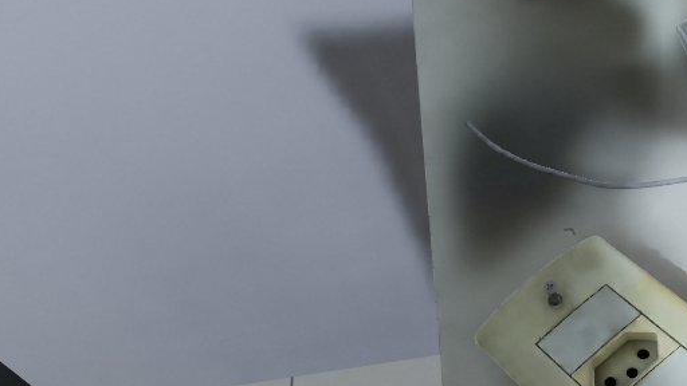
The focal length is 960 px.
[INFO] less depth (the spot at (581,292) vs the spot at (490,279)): The spot at (581,292)
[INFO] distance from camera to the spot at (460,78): 61.9 centimetres
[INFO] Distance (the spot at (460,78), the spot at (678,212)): 16.8 centimetres
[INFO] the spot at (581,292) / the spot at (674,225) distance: 9.5 centimetres
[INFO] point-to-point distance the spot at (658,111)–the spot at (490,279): 13.8 centimetres
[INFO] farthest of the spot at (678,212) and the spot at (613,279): The spot at (678,212)
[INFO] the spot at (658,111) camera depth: 55.3 centimetres
